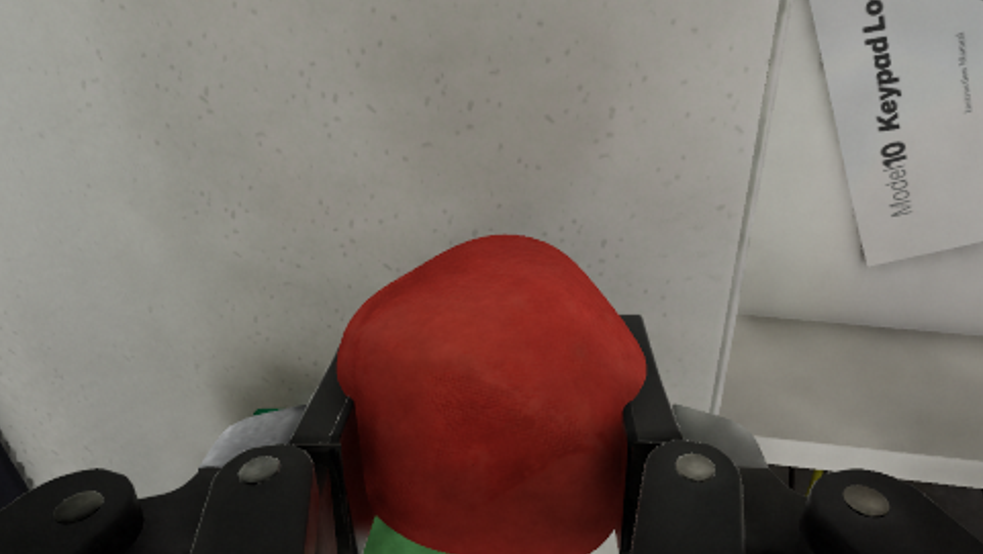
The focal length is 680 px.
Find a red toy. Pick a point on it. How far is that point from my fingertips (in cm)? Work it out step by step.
Where the fingertips would meet: at (501, 356), depth ≈ 12.9 cm
Red toy: at (440, 389), depth ≈ 9.0 cm
Forward = object depth - fingertip depth = 9.0 - 12.9 = -3.9 cm
Right of the fingertips ≈ -0.6 cm
Down from the fingertips ≈ -0.1 cm
Distance = √(forward² + right² + down²) = √((-3.9)² + (-0.6)² + (-0.1)²) = 3.9 cm
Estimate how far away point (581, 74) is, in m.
0.147
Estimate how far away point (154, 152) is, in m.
0.171
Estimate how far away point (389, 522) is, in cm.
10.3
